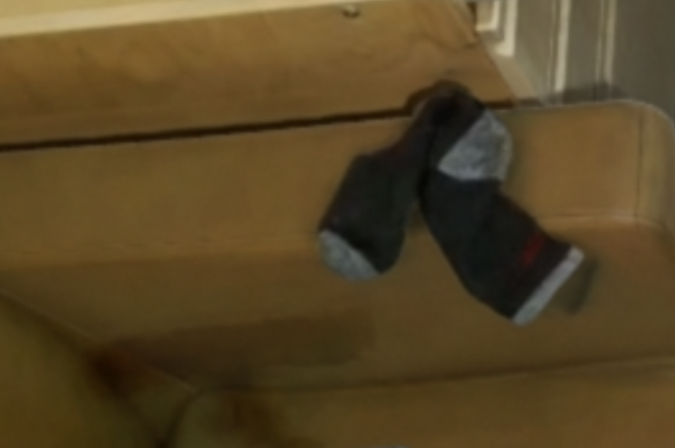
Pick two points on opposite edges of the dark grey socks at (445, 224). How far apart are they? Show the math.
Physical span ≈ 17.1 cm
Edges: (371, 150), (535, 315)
Apparent span = √((535 − 371)² + (315 − 150)²) = 233 px
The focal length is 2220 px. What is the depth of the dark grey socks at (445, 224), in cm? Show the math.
Depth = focal length × physical span / apparent span = 2220 × 17.1 / 233 = 162.9 cm
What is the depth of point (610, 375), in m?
1.777
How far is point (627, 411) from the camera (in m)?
1.750
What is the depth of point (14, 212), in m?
1.737
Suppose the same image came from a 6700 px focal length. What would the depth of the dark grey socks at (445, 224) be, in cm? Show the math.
Depth = focal length × physical span / apparent span = 6700 × 17.1 / 233 = 491.7 cm
